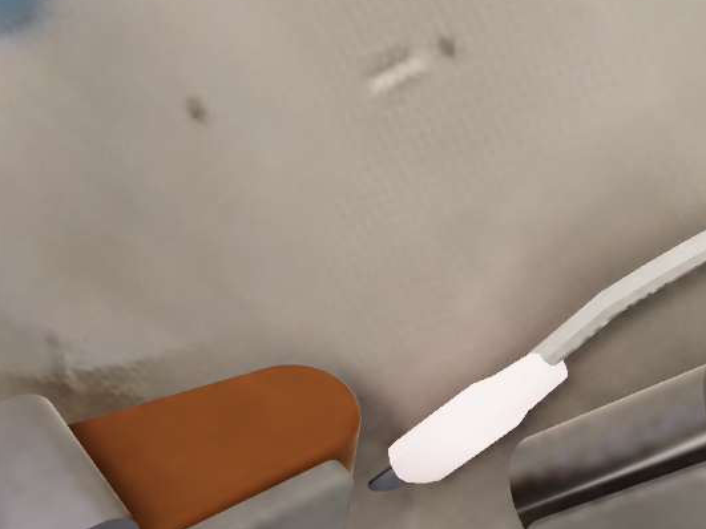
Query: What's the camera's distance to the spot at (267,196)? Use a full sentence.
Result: In camera coordinates, the spot at (267,196) has a depth of 14.0 centimeters.
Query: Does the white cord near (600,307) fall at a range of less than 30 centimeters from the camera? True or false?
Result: true
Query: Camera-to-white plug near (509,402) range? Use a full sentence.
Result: The white plug near (509,402) is at a depth of 12.8 centimeters.
